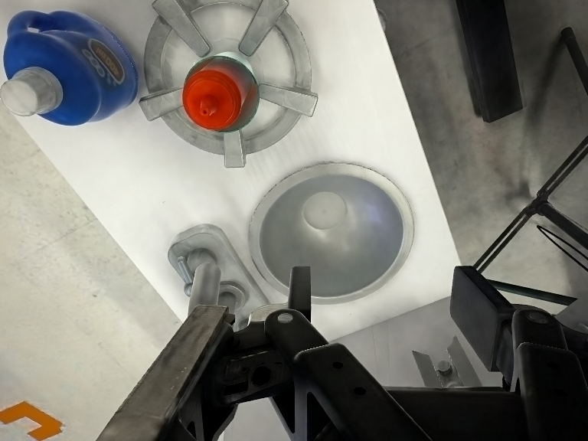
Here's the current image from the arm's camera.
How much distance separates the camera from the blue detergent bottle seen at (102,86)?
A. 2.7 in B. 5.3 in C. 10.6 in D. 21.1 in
C
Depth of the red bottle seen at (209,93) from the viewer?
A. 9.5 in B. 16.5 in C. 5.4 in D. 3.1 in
A
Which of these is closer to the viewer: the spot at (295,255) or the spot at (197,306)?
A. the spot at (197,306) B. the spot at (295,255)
A
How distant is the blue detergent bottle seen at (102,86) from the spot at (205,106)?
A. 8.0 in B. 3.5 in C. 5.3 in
B
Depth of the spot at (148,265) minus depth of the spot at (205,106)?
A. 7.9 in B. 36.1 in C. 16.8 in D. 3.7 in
A
